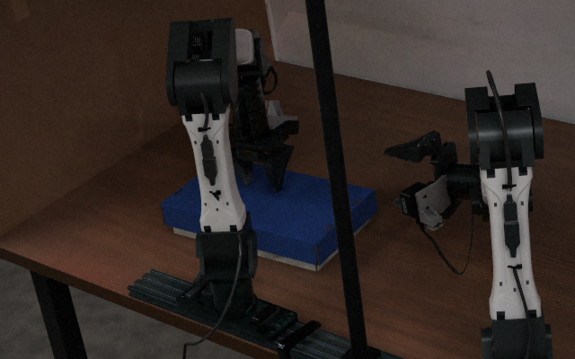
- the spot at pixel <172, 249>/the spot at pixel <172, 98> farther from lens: spot at pixel <172, 249>
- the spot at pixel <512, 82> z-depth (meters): 2.5
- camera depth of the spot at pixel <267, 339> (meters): 1.9
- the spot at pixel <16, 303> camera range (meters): 3.5
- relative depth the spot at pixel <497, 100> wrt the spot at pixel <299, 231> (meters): -0.5
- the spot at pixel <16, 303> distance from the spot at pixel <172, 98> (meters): 1.8
